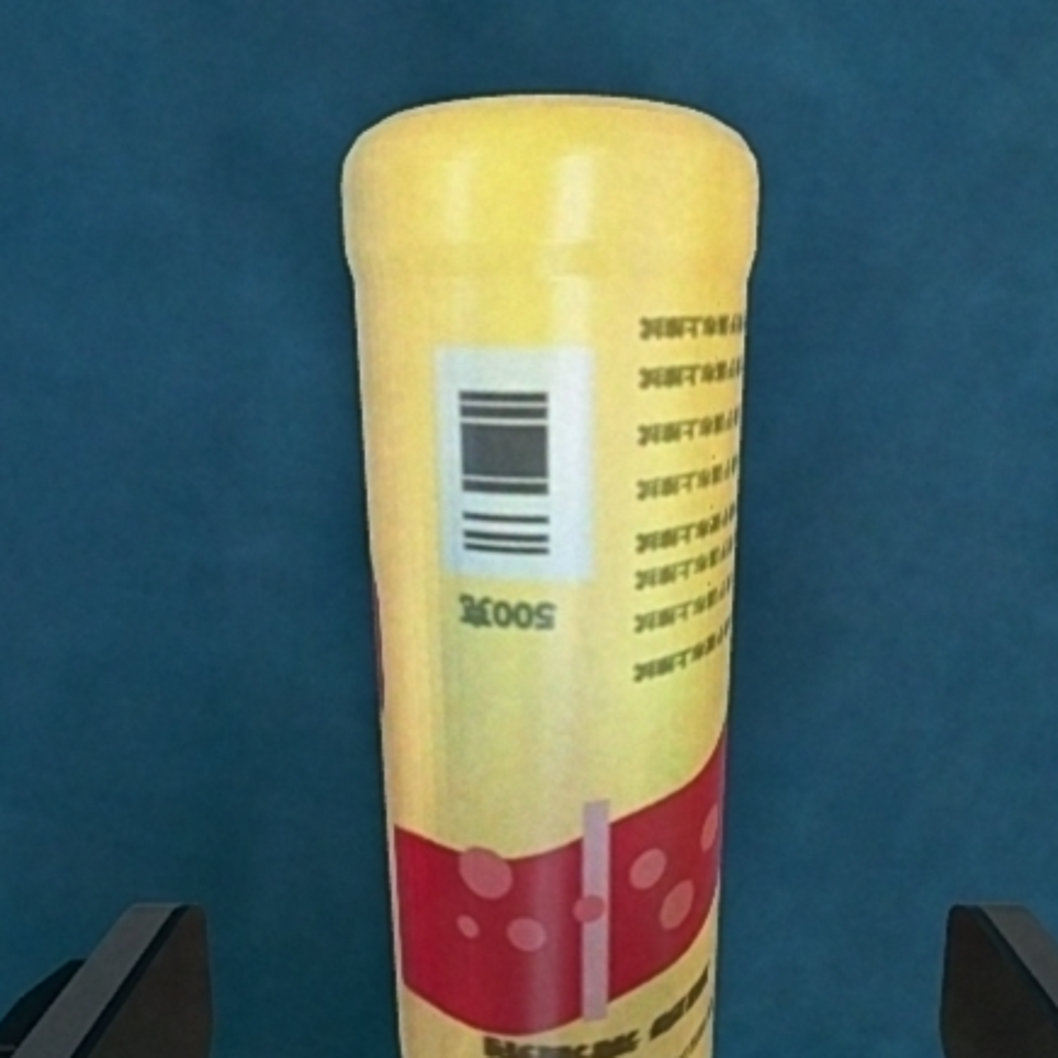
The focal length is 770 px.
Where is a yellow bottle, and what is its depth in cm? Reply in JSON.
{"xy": [514, 215], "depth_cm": 8.7}
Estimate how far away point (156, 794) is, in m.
0.165
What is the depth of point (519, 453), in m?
0.094
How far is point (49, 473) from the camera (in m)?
0.149
